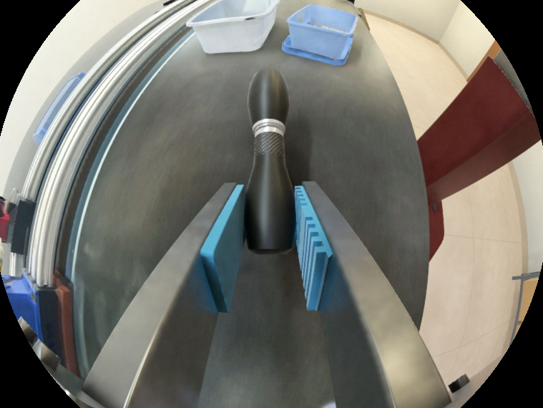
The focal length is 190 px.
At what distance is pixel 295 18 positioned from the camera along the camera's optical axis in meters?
0.15

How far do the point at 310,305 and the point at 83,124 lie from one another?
0.745ft

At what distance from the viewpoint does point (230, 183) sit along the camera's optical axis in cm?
7.8

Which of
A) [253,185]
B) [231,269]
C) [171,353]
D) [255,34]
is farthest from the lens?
[255,34]

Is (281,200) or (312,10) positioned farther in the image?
(312,10)

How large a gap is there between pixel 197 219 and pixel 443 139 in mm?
481

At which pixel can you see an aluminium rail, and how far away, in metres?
(111,59), 0.176 metres

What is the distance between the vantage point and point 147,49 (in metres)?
0.15

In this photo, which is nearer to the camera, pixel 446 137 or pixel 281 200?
pixel 281 200

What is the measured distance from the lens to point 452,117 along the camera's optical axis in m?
0.24

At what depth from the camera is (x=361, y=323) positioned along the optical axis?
20 millimetres

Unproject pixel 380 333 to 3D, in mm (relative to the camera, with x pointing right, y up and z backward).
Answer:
(14, -16, -18)

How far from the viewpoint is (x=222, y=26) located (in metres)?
0.14

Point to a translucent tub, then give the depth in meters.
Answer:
(223, 23), 0.136 meters

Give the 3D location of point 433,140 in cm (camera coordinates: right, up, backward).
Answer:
(37.8, 14.7, -31.6)

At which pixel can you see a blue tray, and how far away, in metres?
[313,42], 0.153 metres

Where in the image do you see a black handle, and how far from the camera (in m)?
(270, 173), 0.074 m

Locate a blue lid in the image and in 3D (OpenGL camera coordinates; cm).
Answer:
(342, 61), at (7.8, 15.6, -16.0)

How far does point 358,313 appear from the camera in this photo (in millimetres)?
22

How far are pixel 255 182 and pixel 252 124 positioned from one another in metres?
0.03

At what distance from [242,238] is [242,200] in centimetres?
1.5

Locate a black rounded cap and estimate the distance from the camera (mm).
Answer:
(269, 113), 83 mm

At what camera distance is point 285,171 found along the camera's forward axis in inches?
3.11
